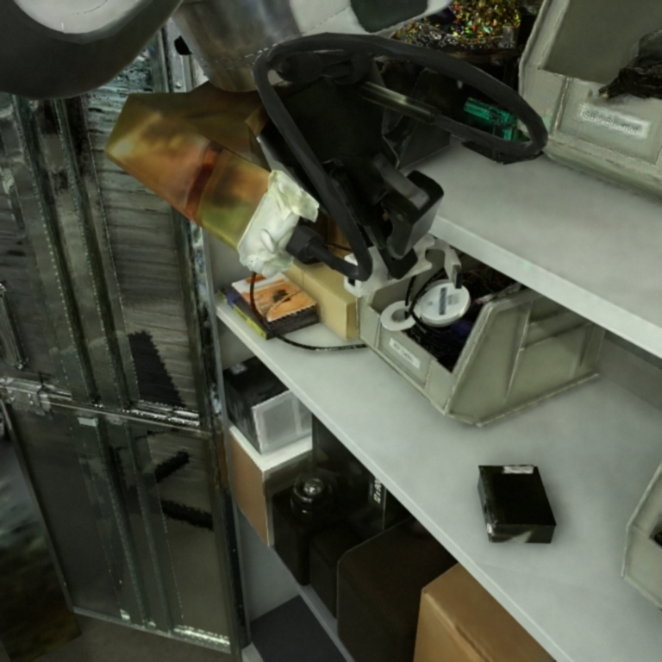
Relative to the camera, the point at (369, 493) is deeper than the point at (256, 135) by 65.9 cm.
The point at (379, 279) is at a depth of 45.3 cm.
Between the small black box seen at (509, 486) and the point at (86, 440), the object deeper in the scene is the point at (86, 440).
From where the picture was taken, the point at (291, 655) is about 147.2 cm away.
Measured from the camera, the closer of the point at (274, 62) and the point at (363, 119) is the point at (274, 62).
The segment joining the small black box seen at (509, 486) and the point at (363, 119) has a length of 46.2 cm.
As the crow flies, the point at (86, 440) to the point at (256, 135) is 104.2 cm.
